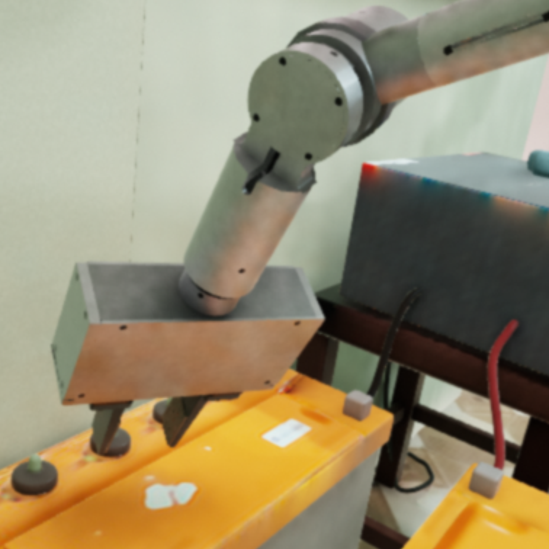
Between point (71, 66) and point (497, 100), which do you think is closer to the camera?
point (71, 66)

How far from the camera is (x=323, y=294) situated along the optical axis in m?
0.865

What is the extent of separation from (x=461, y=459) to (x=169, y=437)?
1.009m

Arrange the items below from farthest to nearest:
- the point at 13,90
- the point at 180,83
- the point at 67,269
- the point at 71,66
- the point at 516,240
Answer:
the point at 516,240 → the point at 180,83 → the point at 67,269 → the point at 71,66 → the point at 13,90

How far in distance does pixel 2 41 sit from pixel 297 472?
401 mm

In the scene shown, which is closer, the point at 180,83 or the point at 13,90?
the point at 13,90

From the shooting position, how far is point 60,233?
544mm

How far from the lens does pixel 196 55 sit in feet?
2.005

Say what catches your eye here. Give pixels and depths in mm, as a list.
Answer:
- black cable (391, 336): 739 mm
- red cable (501, 342): 687 mm

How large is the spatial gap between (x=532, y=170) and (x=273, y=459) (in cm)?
52.5

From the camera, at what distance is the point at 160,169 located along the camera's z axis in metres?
0.614

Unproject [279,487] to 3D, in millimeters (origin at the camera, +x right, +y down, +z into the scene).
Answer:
(4, 177, 571)

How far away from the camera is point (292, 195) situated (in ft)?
1.099

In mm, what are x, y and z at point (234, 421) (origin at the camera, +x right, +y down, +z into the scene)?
(-38, 141, 661)

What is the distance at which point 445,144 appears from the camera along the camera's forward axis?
44.05 inches

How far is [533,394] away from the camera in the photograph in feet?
2.318

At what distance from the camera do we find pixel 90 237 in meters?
0.570

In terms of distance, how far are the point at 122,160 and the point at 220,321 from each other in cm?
23.3
